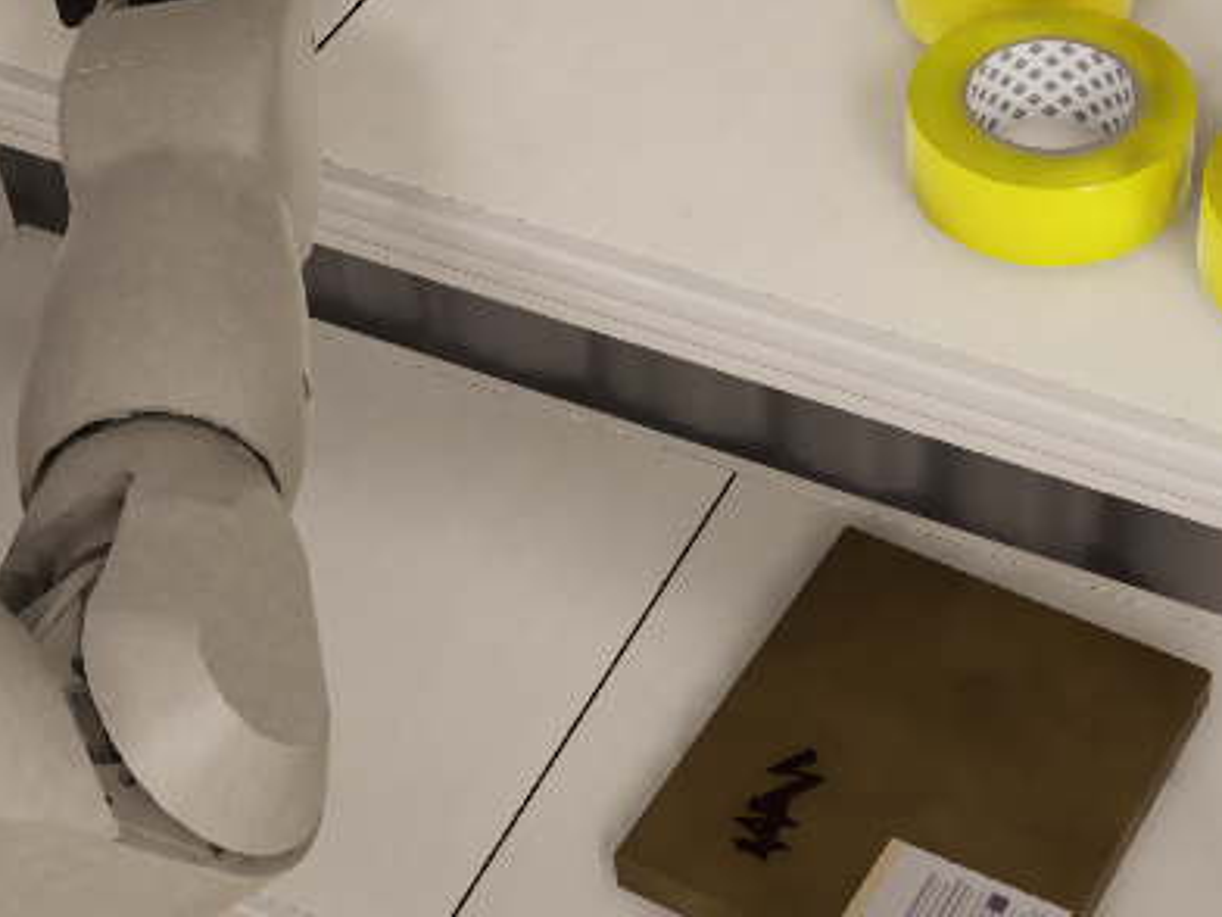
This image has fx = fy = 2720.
Question: Let's figure out how wide the bright yellow tape roll @ <1151, 85> is.
Answer: about 0.4 ft

Question: Give me the depth of the bright yellow tape roll @ <1151, 85>.
Answer: about 4.1 ft

